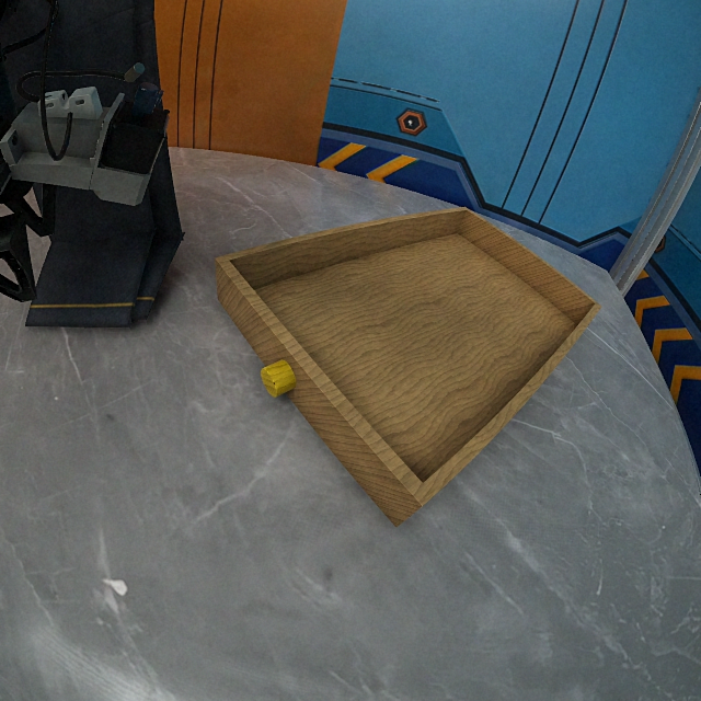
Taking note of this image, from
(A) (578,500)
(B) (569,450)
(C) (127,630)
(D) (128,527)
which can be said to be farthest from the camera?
(B) (569,450)

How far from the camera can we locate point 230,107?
0.468 m

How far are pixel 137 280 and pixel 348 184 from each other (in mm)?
354

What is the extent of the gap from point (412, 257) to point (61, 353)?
1.080 ft

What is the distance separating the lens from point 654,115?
31.6 centimetres

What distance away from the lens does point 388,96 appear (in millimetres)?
428

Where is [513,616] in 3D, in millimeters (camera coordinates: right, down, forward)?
(89, 145, 139)

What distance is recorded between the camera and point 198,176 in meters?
0.423

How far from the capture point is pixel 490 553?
16.4 centimetres

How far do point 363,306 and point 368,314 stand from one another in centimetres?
1.1

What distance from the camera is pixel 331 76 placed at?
16.38 inches

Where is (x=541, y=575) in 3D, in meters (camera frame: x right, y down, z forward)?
(0.113, 0.133, 0.156)

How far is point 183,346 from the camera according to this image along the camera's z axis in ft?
0.732

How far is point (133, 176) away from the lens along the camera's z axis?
137mm

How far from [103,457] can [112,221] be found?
18.1 cm

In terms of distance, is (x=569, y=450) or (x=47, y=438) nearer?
(x=47, y=438)
